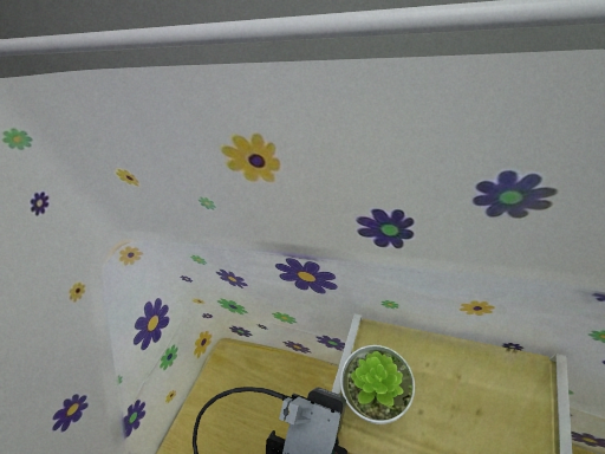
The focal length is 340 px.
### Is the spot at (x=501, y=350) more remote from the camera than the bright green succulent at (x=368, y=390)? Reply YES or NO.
YES

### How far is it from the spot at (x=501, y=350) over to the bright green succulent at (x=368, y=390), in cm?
24.2 cm

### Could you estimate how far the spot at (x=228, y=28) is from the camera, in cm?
30.7 cm

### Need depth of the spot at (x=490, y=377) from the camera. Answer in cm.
49.2 cm

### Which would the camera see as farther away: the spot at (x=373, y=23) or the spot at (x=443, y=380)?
the spot at (x=443, y=380)

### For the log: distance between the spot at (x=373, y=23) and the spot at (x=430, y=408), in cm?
48.1 cm

